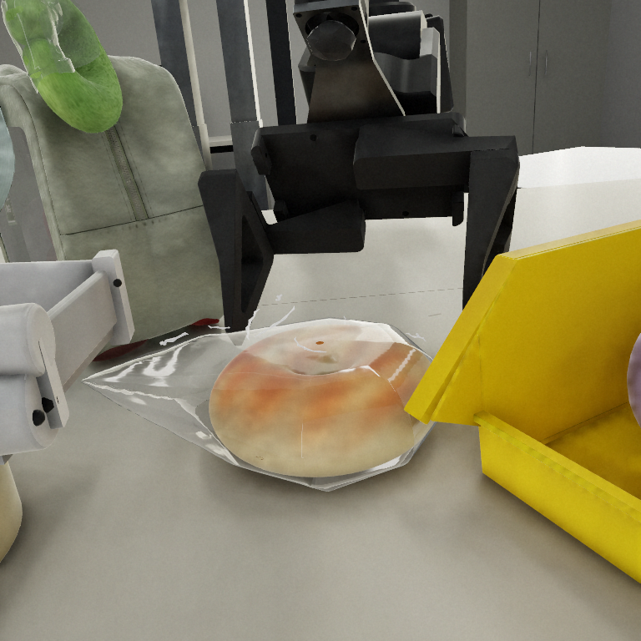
Q: Which is at less depth: point column 619, row 618 or point column 184, row 29?
A: point column 619, row 618
Q: point column 68, row 76 vs point column 49, row 532, which is further away
A: point column 68, row 76
Q: From the viewpoint of this shot, is point column 619, row 379 under 20 inches away? Answer yes or no.
A: yes
